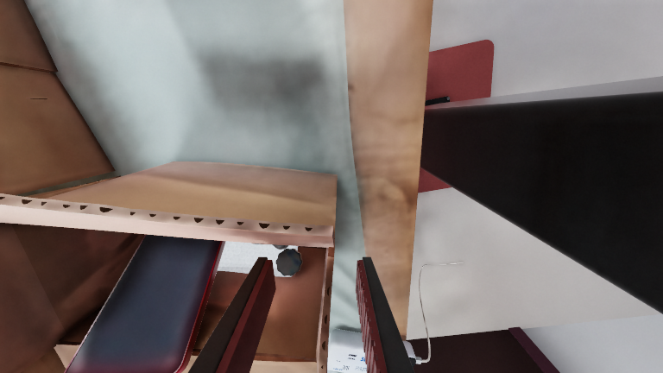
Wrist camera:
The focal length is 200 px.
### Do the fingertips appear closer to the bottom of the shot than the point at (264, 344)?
No.

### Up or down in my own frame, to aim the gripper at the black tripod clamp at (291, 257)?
Down.

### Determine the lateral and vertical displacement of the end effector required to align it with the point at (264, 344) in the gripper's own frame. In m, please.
Left 0.045 metres; down 0.090 metres.

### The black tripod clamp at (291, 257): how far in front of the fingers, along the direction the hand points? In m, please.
0.095 metres.

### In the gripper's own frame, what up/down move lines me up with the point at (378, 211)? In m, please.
Down 0.040 metres.

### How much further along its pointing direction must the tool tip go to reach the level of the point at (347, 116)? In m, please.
0.152 metres.

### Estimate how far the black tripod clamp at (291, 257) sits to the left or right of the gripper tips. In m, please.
Left 0.036 metres.

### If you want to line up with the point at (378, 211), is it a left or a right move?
Right.

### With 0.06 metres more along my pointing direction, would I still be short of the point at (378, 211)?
Yes.

